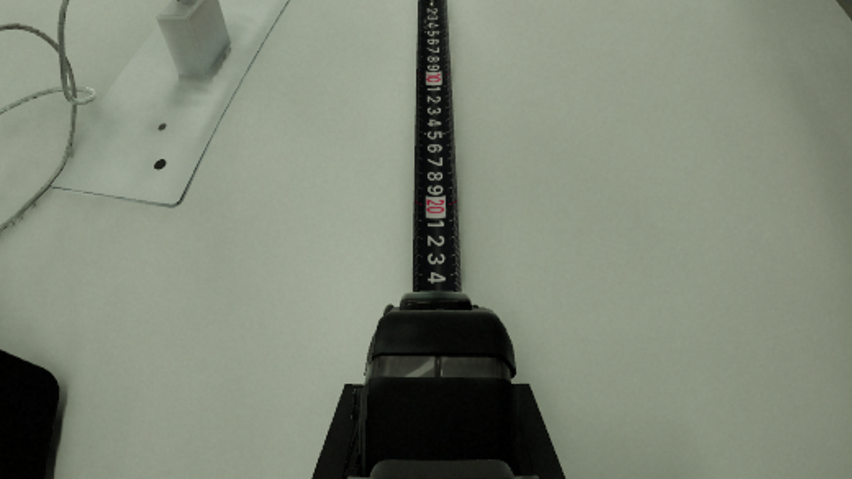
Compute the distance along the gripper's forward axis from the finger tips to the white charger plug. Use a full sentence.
The along-axis distance from the fingertips to the white charger plug works out to 0.17 m.
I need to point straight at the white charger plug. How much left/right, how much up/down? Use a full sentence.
To aim the arm at the white charger plug, jog it 0.16 m left and 0.16 m up.
